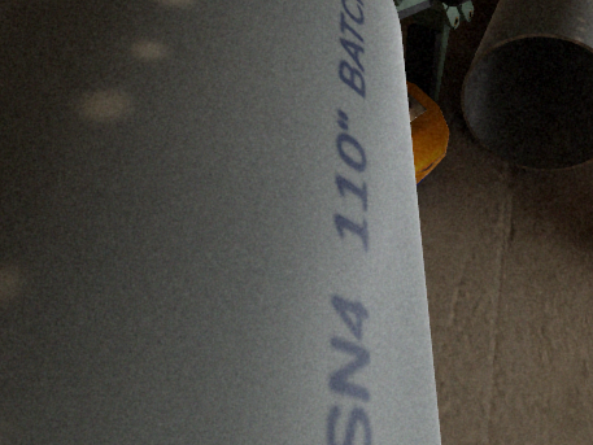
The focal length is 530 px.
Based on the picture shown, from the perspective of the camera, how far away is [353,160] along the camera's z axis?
9.1 cm

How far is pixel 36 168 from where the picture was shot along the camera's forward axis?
71 millimetres

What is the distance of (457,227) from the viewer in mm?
332

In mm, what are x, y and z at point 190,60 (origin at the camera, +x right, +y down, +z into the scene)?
(-15, -25, 85)

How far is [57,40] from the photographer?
0.086 meters

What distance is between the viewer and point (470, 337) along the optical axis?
11.59 inches

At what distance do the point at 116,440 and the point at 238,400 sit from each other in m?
0.011

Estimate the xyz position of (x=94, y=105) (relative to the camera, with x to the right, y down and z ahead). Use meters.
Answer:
(-0.025, -0.016, 0.078)

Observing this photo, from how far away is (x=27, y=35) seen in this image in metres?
0.087

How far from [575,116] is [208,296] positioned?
413mm

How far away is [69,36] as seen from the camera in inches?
3.39

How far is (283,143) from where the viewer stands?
0.083 metres

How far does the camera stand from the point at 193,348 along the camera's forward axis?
6.2 cm

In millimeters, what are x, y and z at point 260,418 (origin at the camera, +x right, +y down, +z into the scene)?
(-3, 20, 61)
